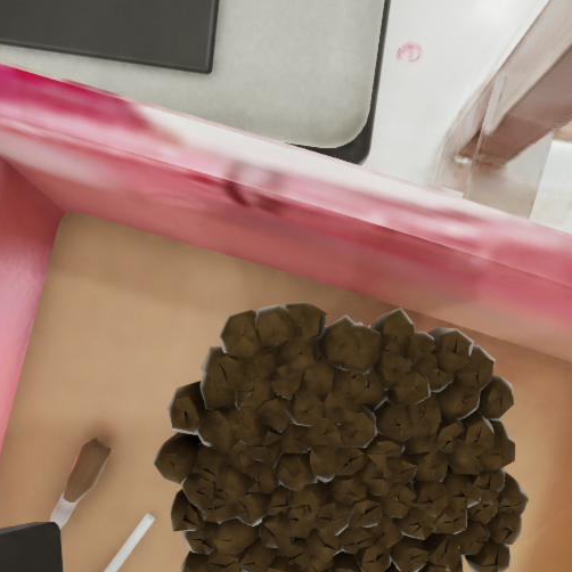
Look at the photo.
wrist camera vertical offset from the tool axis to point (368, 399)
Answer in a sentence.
Point (368, 399) is 1.9 cm up.
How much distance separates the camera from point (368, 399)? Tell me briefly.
8.2 cm from the camera.
